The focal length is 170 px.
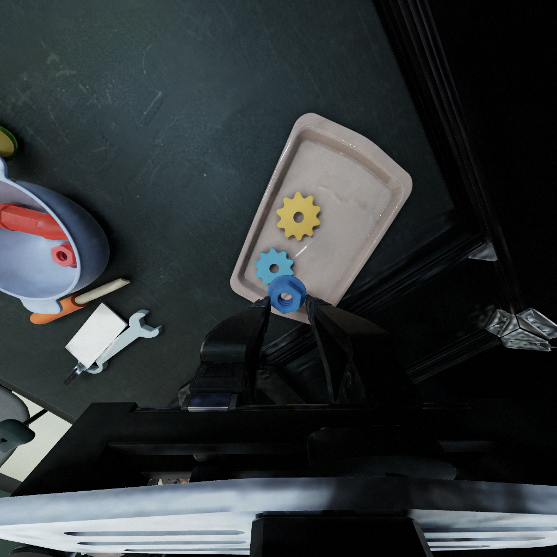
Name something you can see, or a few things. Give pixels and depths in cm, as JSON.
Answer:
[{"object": "white toy cleaver", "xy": [90, 346], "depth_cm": 25.3}, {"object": "grey blue wrench", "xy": [116, 346], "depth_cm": 25.6}, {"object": "blue nut", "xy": [284, 307], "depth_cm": 13.7}, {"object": "gear", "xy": [270, 259], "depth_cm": 21.3}, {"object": "orange toy screwdriver", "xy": [69, 305], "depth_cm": 22.1}]

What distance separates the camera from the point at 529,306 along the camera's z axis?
237mm

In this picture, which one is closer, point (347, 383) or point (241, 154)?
point (347, 383)

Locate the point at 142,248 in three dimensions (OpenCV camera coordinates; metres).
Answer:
(-0.178, -0.040, 0.218)

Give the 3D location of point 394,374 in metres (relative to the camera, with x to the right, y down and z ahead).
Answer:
(0.046, 0.038, 0.066)

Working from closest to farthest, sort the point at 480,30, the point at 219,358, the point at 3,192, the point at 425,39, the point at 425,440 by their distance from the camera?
1. the point at 425,440
2. the point at 219,358
3. the point at 480,30
4. the point at 425,39
5. the point at 3,192

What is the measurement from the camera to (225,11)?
150mm

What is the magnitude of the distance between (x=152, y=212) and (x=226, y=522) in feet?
0.847

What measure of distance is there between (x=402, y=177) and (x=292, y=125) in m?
0.132

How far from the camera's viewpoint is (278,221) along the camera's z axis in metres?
0.206

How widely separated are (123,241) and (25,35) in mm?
190

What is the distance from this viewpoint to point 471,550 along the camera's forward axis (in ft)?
0.545

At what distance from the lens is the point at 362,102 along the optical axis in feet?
0.562

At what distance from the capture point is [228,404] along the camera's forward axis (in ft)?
0.189

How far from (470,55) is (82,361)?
0.578m

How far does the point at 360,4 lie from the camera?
0.149 meters

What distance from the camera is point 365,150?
0.571ft

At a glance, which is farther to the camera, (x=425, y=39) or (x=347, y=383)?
(x=425, y=39)
